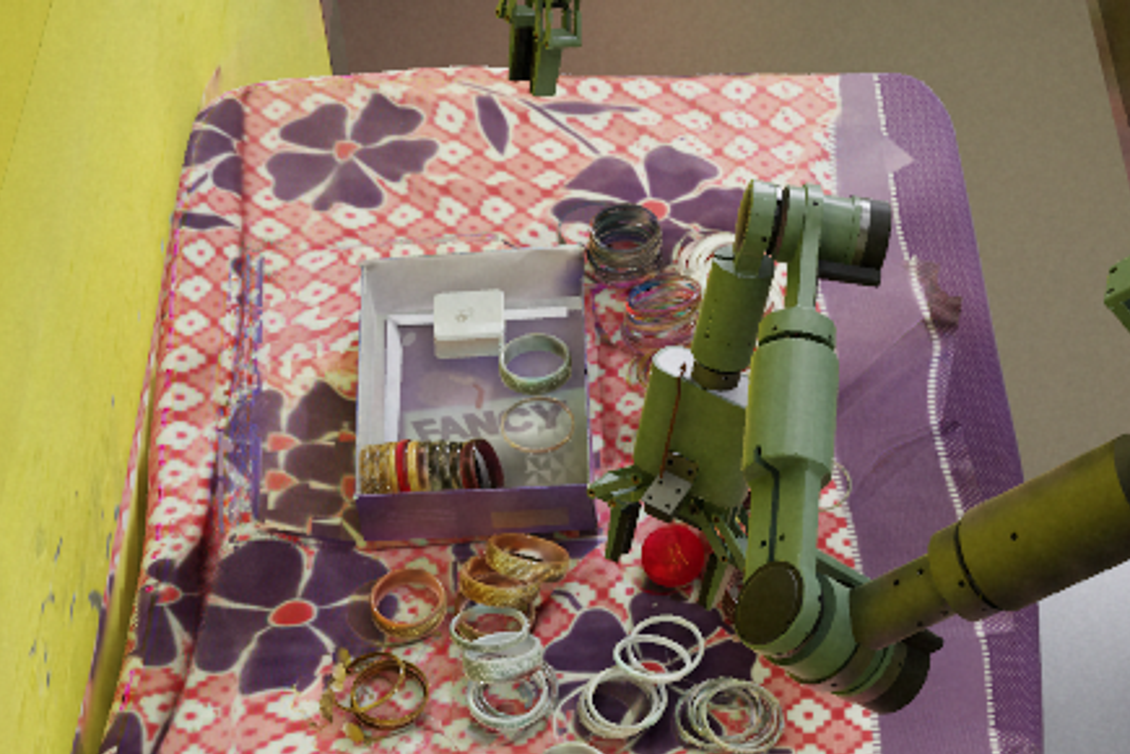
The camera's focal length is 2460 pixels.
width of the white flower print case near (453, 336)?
I'd put it at 0.2 ft.
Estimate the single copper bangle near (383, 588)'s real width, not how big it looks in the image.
roughly 0.2 ft
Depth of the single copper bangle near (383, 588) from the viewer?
The depth is 6.9 ft.
